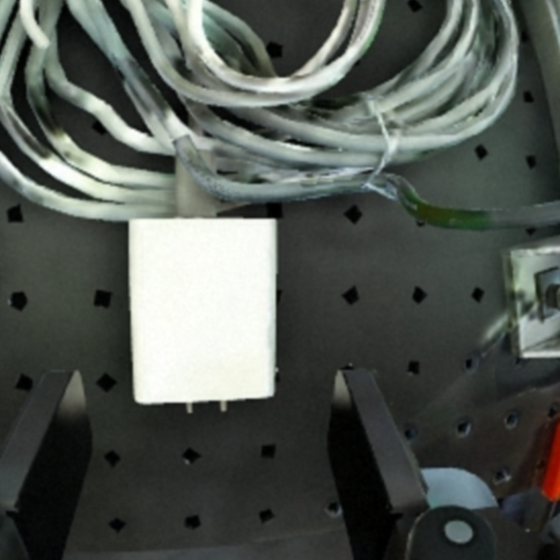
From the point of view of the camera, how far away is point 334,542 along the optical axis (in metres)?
0.182

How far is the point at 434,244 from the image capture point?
165 millimetres

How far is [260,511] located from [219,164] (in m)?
0.115

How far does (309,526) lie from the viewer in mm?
164

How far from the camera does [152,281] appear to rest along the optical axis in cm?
12.2

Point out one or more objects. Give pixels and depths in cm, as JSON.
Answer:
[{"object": "coiled grey cable", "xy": [428, 99], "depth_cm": 14.1}, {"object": "white power adapter", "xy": [187, 291], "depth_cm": 12.4}]

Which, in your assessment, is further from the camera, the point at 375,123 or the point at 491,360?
the point at 491,360

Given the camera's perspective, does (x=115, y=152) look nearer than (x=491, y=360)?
Yes

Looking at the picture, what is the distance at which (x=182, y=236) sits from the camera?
123 mm

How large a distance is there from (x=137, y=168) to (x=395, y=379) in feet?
0.350

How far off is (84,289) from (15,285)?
0.021 meters

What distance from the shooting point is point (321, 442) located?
0.161 m

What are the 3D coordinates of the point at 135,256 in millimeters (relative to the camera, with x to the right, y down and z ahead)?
(-35, -6, 120)

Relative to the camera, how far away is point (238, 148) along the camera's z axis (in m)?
0.132

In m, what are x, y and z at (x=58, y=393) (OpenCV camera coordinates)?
(-0.040, 0.020, 0.083)

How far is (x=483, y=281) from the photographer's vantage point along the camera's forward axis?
0.172 m

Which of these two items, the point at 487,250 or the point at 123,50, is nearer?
the point at 123,50

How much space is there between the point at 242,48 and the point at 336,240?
0.065 meters
